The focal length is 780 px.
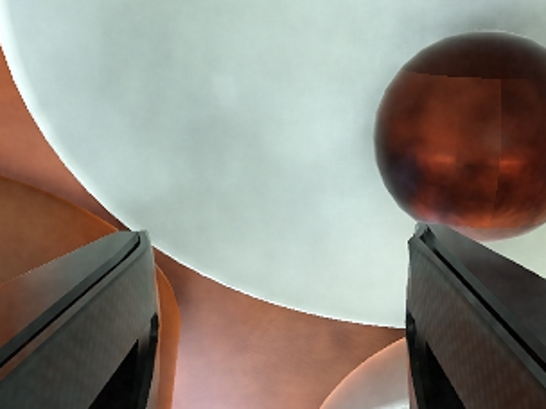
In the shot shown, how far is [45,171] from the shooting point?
0.793 ft

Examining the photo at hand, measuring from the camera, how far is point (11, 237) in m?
0.23

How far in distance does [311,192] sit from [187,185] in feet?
0.11

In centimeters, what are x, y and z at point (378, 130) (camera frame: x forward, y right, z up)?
(16.8, 2.3, 1.6)

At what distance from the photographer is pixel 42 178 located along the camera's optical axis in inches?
9.62

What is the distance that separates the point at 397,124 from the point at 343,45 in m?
0.04

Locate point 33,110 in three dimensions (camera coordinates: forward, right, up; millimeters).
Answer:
(143, -43, 17)

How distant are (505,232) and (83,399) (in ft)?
0.38

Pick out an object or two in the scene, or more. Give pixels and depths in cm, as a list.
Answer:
- reddish-brown ball [482,112]: 14.9 cm

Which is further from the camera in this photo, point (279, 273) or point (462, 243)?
point (279, 273)

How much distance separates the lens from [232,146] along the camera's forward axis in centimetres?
18.7

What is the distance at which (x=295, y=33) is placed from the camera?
0.596ft

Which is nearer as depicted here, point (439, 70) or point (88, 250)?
point (88, 250)

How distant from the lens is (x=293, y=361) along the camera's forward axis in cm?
33.4

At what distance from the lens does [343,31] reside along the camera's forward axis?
7.23 inches

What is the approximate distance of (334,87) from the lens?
0.19m

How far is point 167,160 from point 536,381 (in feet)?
0.45

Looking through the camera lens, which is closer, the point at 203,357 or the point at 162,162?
the point at 162,162
